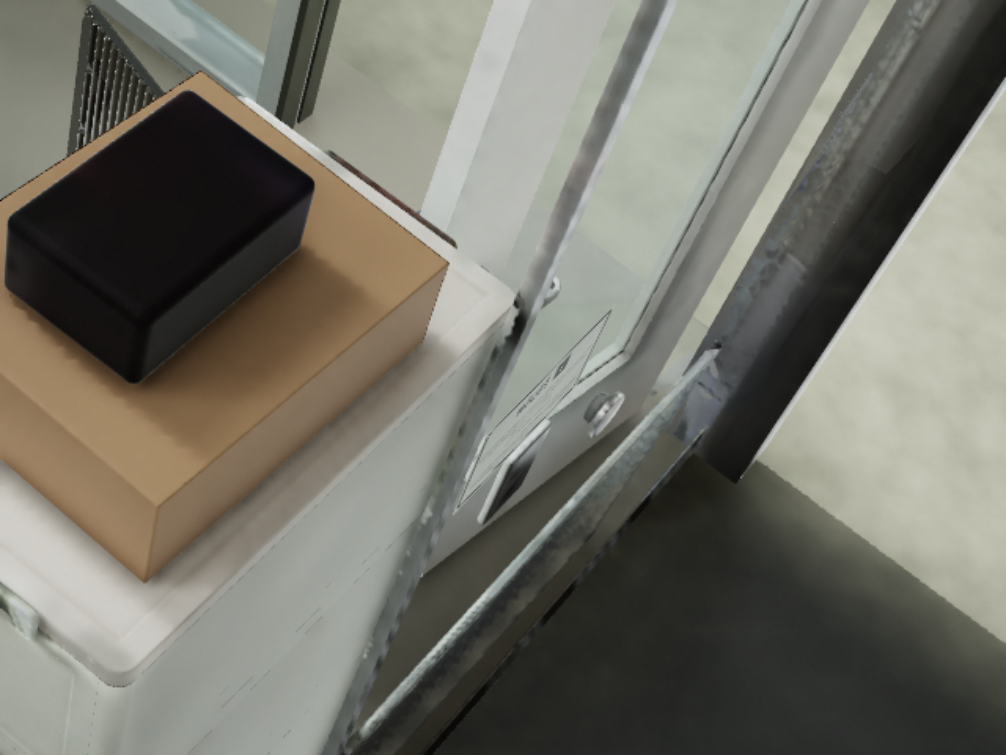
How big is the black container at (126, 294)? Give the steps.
Physical span ≈ 19.1 cm
Edges: (48, 321), (261, 141)
Span in pixels = √((261 - 48)² + (321 - 141)²) = 279 px
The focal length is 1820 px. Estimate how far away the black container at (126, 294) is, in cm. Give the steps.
Depth = focal length × physical span / span in pixels = 1820 × 19.1 / 279 = 124.6 cm
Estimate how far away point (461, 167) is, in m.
1.958
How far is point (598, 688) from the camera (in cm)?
308.6
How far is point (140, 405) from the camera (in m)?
1.195
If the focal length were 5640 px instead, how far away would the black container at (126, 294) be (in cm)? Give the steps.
Depth = focal length × physical span / span in pixels = 5640 × 19.1 / 279 = 386.1 cm
